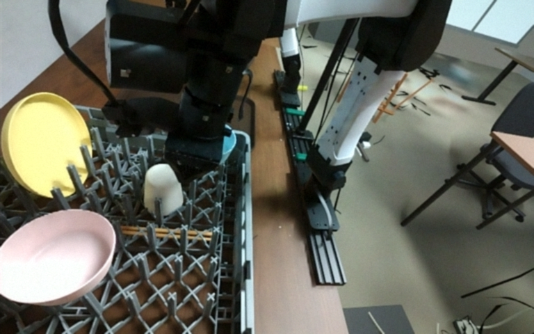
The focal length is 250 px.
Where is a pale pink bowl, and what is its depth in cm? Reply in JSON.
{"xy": [55, 264], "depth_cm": 33.7}
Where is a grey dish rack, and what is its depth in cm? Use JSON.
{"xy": [240, 296], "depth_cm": 42.9}
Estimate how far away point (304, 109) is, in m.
2.492
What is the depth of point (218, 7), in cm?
20.1
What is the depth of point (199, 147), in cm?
30.1
